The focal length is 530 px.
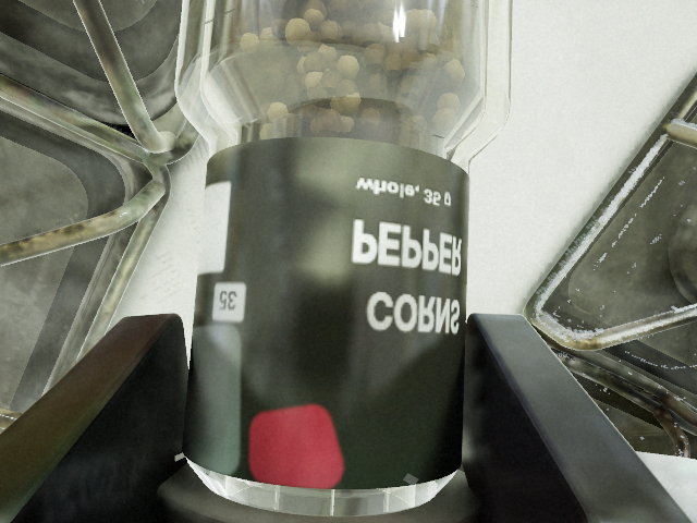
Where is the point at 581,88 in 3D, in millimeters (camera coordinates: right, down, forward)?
(98, -73, 226)

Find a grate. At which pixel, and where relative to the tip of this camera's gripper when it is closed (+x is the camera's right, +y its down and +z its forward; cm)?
(547, 330), offset (9.5, 1.6, 17.5)

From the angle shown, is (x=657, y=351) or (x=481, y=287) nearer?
(x=481, y=287)

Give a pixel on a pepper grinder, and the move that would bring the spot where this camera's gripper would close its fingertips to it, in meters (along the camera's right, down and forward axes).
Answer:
(290, 233), offset (-0.003, -0.019, -0.018)

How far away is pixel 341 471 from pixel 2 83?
0.20m

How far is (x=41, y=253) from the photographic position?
0.18m

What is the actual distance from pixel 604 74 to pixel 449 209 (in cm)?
20.3

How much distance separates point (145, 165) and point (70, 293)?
0.08 metres

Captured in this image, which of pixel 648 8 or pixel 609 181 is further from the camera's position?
pixel 609 181

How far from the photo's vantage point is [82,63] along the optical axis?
0.678 ft

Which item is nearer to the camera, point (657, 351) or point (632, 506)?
point (632, 506)

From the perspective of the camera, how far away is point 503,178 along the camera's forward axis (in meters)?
0.24

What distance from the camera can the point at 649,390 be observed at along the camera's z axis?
11.40 inches

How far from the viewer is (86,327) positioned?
23.5 cm

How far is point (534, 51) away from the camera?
21.7cm

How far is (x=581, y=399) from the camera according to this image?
0.157 ft

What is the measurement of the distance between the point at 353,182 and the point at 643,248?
0.907 feet

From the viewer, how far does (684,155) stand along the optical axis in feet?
0.86

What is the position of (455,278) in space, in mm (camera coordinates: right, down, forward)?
(12, 2, 62)
